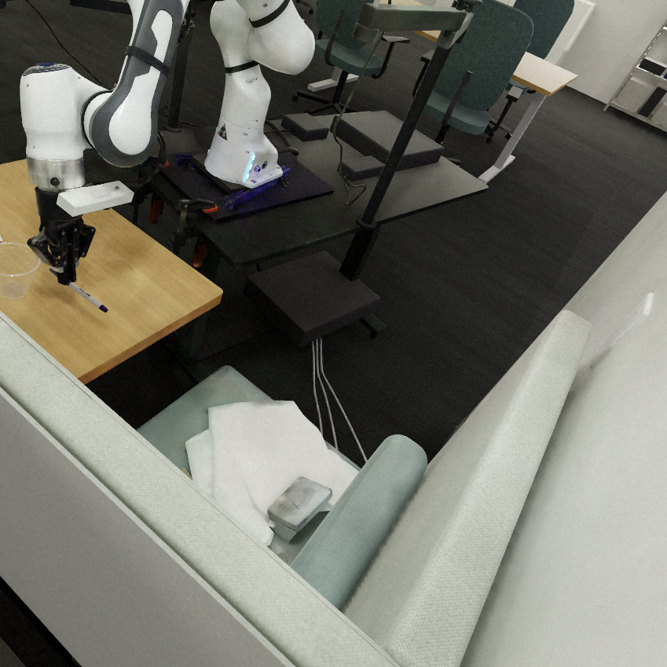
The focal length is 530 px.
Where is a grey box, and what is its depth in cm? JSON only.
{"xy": [308, 495], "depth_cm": 112.2}
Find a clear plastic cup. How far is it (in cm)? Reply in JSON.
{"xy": [2, 261], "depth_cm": 100.2}
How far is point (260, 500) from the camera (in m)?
1.136
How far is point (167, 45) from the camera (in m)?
0.786
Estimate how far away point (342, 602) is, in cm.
78.8
